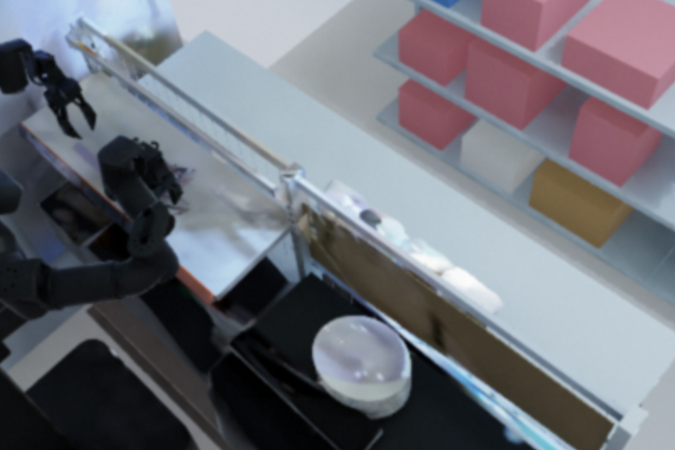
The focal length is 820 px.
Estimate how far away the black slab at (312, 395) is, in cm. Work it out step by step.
True size ≈ 45.1 cm
Edge pixels: (240, 330), (369, 447)
Size in the image = √((369 − 240)² + (447 − 330)²) = 174 px
Distance from the camera = focal length × true size ÷ size in the image = 820 × 45.1 ÷ 174 = 212.5 cm
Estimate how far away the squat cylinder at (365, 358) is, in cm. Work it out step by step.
True size ≈ 23.4 cm
Edge pixels: (314, 358), (409, 358)
Size in the image = 409 − 314 = 95 px
Distance from the camera = focal length × true size ÷ size in the image = 820 × 23.4 ÷ 95 = 202.0 cm
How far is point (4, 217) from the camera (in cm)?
280.8
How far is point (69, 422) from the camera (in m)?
2.759
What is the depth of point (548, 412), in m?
1.801
